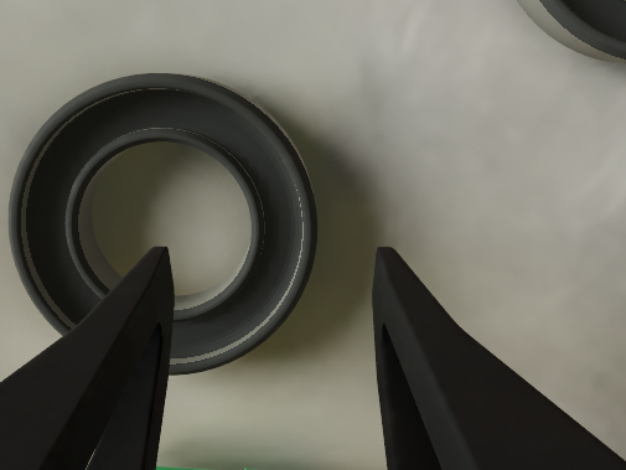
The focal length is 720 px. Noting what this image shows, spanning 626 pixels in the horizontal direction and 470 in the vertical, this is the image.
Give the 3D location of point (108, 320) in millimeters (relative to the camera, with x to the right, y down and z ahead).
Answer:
(-30, 13, 106)

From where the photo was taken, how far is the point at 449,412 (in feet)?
0.283

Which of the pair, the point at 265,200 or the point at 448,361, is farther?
the point at 265,200

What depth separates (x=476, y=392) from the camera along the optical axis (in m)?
0.090

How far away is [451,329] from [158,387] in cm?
5.5

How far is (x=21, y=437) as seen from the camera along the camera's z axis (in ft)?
0.261

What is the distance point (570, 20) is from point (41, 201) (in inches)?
5.14

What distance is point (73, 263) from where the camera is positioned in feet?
0.577

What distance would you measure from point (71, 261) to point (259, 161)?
0.053 metres

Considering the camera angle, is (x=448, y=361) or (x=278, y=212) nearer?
(x=448, y=361)

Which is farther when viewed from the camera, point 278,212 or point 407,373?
point 278,212

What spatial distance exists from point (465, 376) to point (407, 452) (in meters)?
0.035

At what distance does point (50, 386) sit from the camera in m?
0.089

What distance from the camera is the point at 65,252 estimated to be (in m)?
0.175

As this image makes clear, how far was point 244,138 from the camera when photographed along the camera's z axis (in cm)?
17.1

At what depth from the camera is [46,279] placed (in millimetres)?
176

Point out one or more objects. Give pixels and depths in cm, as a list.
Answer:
- dark grey ring (71, 266): 17.6 cm

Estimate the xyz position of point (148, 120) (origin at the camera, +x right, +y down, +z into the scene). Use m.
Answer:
(-0.039, -0.027, 0.169)
